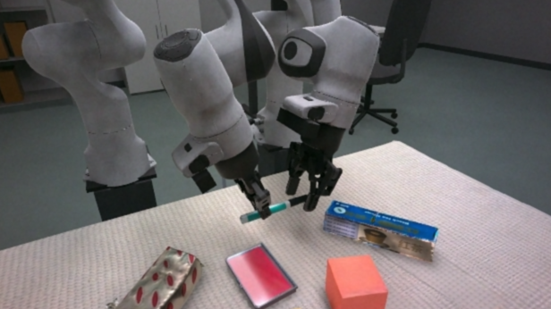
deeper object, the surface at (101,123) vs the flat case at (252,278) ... surface at (101,123)
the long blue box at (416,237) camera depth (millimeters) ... 617
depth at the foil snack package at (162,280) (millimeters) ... 542
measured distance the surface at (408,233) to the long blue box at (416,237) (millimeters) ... 15
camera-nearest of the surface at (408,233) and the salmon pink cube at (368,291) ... salmon pink cube at (368,291)
